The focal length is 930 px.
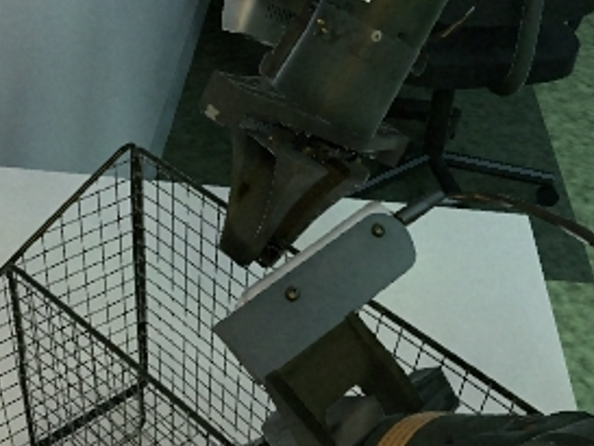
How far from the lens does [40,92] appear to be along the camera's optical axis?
50.71 inches

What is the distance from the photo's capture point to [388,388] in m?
0.326

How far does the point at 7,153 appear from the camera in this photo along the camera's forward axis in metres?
1.170

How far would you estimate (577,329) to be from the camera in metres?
1.935

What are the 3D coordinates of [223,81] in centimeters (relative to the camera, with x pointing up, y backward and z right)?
(6.3, -41.8, -3.2)

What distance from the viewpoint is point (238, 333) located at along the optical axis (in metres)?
0.309

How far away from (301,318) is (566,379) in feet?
1.620

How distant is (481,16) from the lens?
1.768 meters

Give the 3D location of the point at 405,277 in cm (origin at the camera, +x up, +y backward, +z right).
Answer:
(-5.0, -84.4, 10.0)

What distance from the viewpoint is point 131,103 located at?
1958 millimetres

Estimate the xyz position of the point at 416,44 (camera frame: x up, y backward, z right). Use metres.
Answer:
(0.086, -0.445, 0.058)

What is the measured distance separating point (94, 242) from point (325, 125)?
460 mm

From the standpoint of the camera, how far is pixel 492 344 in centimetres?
77.8

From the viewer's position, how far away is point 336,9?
1.437ft
